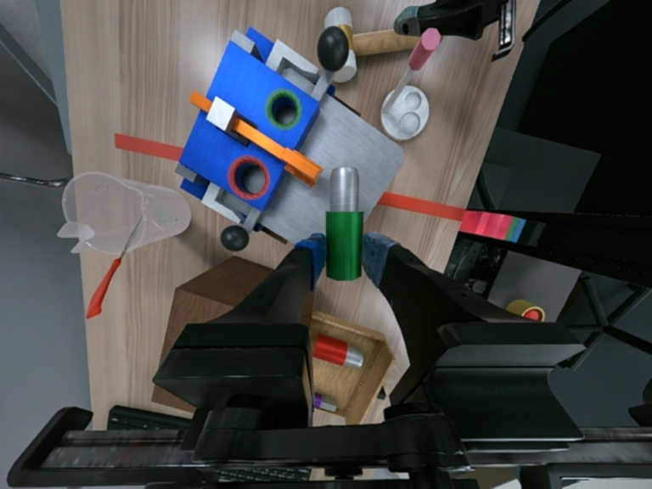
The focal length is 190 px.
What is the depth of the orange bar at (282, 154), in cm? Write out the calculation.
Physical size ≈ 7.1 cm
Edges: (234, 124), (318, 177)
Size in pixels = √((318 - 234)² + (177 - 124)²) = 99 px
Distance = focal length · physical size / size in pixels = 190 · 7.1 / 99 = 13.6 cm
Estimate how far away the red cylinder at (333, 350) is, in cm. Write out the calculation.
Physical size ≈ 6.7 cm
Edges: (312, 344), (362, 359)
Size in pixels = √((362 - 312)² + (359 - 344)²) = 52 px
Distance = focal length · physical size / size in pixels = 190 · 6.7 / 52 = 24.5 cm
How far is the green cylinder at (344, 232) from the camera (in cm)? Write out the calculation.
Physical size ≈ 6.3 cm
Edges: (344, 167), (344, 281)
Size in pixels = 281 - 167 = 114 px
Distance = focal length · physical size / size in pixels = 190 · 6.3 / 114 = 10.5 cm
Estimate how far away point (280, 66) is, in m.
0.144
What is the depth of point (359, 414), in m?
0.243
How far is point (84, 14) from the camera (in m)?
0.246
